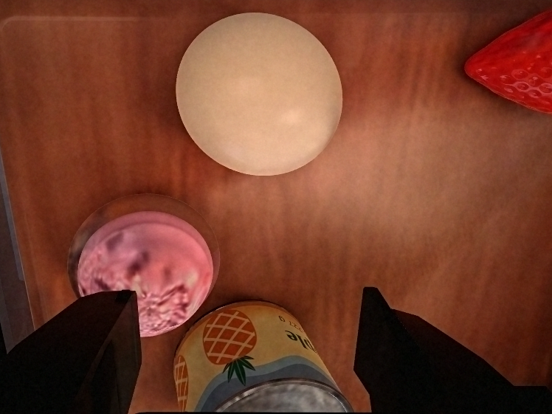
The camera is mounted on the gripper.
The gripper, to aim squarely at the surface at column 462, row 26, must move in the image up.
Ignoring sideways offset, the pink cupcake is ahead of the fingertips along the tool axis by 2.7 centimetres.
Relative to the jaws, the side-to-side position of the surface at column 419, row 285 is 9.0 centimetres to the right.
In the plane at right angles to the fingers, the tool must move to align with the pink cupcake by 2.6 centimetres to the left and 0.3 centimetres up.
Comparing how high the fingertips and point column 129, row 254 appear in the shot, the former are lower.
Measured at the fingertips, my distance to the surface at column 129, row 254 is 4.3 centimetres.
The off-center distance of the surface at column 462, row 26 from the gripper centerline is 8.9 centimetres to the right.
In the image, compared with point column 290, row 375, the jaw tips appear higher.
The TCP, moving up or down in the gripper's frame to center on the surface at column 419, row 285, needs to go 5.0 centimetres down.
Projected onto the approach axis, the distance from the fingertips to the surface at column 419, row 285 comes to 10.0 centimetres.
